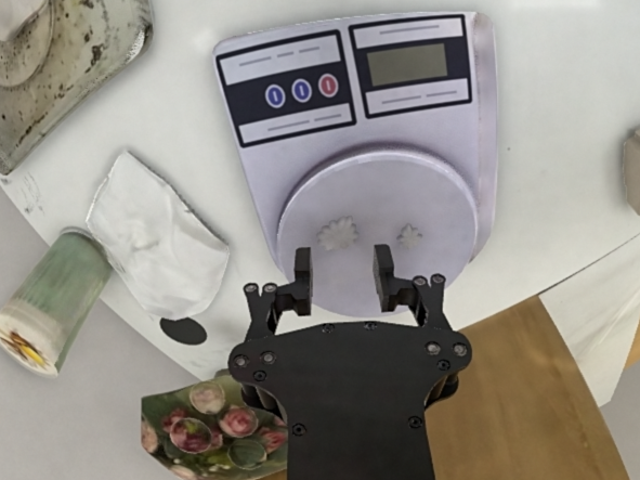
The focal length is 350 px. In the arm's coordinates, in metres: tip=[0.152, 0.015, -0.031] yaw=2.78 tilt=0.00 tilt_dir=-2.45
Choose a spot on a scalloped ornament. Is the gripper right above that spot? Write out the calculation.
Scalloped ornament: at (344, 228)
Where the gripper would land: (339, 218)
Error right in the picture ≈ 0.003 m
Error up in the picture ≈ -0.005 m
Picture right, in the arm's axes = (cos(yaw), sin(yaw)) = (cos(2.78), sin(2.78)) = (-0.935, 0.354)
Picture up, in the arm's axes = (-sin(yaw), cos(yaw)) = (-0.354, -0.935)
Move = error right * picture right + error up * picture up = 0.003 * (-0.935, 0.354) + (-0.005) * (-0.354, -0.935) = (-0.001, 0.006) m
New position = tip + move = (0.152, 0.015) + (-0.001, 0.006) = (0.151, 0.021) m
Length of the move = sqrt((-0.001)^2 + 0.006^2) = 0.006 m
Lined up (within 0.02 m)? 0.006 < 0.02, so yes
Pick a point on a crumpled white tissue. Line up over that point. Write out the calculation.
Crumpled white tissue: at (142, 232)
Where the gripper would land: (339, 218)
Error right in the picture ≈ -0.153 m
Error up in the picture ≈ -0.023 m
Picture right, in the arm's axes = (cos(yaw), sin(yaw)) = (cos(2.78), sin(2.78)) = (-0.935, 0.354)
Picture up, in the arm's axes = (-sin(yaw), cos(yaw)) = (-0.354, -0.935)
Move = error right * picture right + error up * picture up = -0.153 * (-0.935, 0.354) + (-0.023) * (-0.354, -0.935) = (0.151, -0.033) m
New position = tip + move = (0.152, 0.015) + (0.151, -0.033) = (0.303, -0.018) m
Length of the move = sqrt(0.151^2 + (-0.033)^2) = 0.155 m
Lined up before the move (within 0.02 m)? 0.155 >= 0.02, so no
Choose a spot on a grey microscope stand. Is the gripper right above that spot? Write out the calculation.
Grey microscope stand: at (18, 121)
Where the gripper would land: (339, 218)
Error right in the picture ≈ -0.241 m
Error up in the picture ≈ 0.083 m
Picture right, in the arm's axes = (cos(yaw), sin(yaw)) = (cos(2.78), sin(2.78)) = (-0.935, 0.354)
Picture up, in the arm's axes = (-sin(yaw), cos(yaw)) = (-0.354, -0.935)
Move = error right * picture right + error up * picture up = -0.241 * (-0.935, 0.354) + 0.083 * (-0.354, -0.935) = (0.196, -0.163) m
New position = tip + move = (0.152, 0.015) + (0.196, -0.163) = (0.348, -0.148) m
Length of the move = sqrt(0.196^2 + (-0.163)^2) = 0.255 m
Lined up (within 0.02 m)? 0.255 >= 0.02, so no
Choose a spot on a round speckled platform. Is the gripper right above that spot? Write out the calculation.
Round speckled platform: at (30, 53)
Where the gripper would land: (339, 218)
Error right in the picture ≈ -0.205 m
Error up in the picture ≈ 0.130 m
Picture right, in the arm's axes = (cos(yaw), sin(yaw)) = (cos(2.78), sin(2.78)) = (-0.935, 0.354)
Picture up, in the arm's axes = (-sin(yaw), cos(yaw)) = (-0.354, -0.935)
Move = error right * picture right + error up * picture up = -0.205 * (-0.935, 0.354) + 0.130 * (-0.354, -0.935) = (0.146, -0.194) m
New position = tip + move = (0.152, 0.015) + (0.146, -0.194) = (0.298, -0.179) m
Length of the move = sqrt(0.146^2 + (-0.194)^2) = 0.243 m
Lined up (within 0.02 m)? 0.243 >= 0.02, so no
